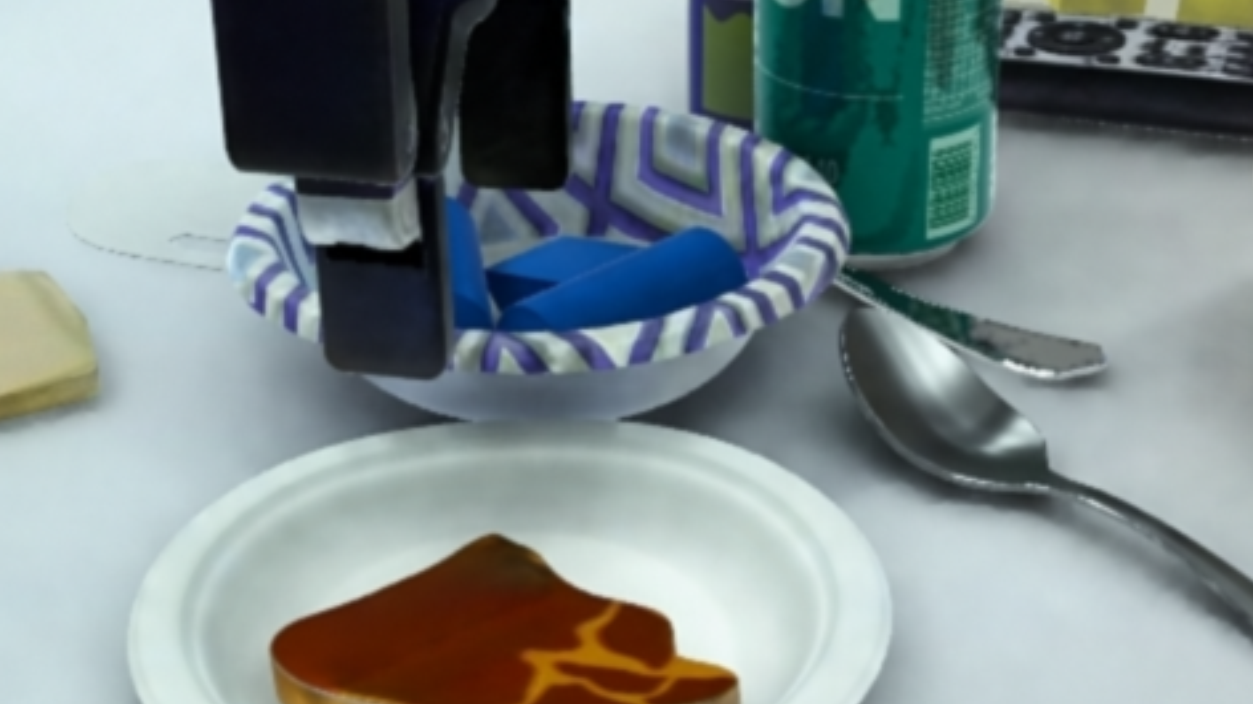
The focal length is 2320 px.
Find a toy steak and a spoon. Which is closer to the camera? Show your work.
Toy steak: at (580, 678), depth ≈ 44.3 cm
Spoon: at (909, 386), depth ≈ 55.1 cm
Comparison: 44.3 < 55.1
Answer: toy steak
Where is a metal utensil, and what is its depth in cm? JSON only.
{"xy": [1010, 357], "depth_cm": 58.0}
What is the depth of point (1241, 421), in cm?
55.6
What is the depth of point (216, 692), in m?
0.451
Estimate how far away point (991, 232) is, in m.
0.648
